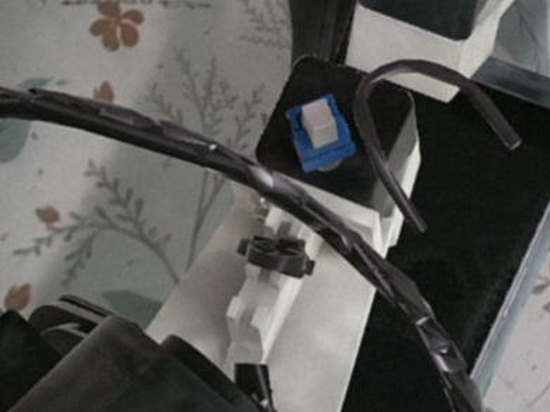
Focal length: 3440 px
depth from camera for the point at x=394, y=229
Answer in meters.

I'd say 0.841 metres.

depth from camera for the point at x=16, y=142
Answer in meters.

I'd say 1.056 metres.

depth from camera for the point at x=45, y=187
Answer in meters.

I'd say 1.051 metres.

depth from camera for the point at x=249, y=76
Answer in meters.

I'd say 1.059 metres.

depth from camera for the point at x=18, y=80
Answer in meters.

I'd say 1.063 metres.

